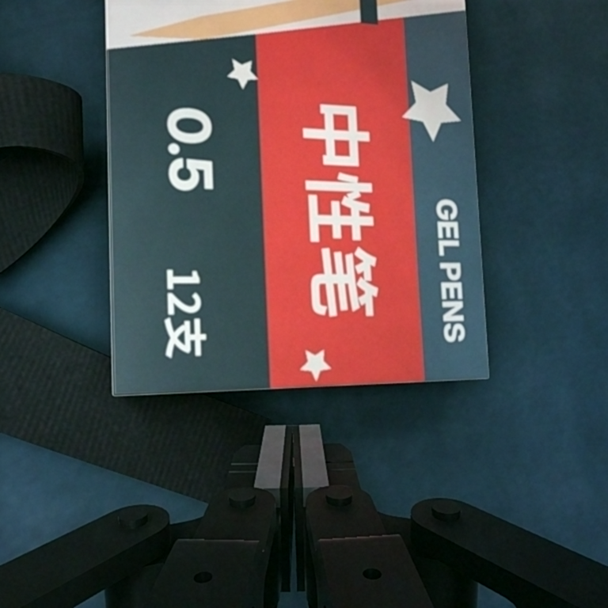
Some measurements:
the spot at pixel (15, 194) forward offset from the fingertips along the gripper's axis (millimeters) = 17
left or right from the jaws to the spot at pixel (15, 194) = left
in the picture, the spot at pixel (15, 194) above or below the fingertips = above
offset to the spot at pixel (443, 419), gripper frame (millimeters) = 44 right, 3 up, 29 forward
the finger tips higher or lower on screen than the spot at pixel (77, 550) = higher
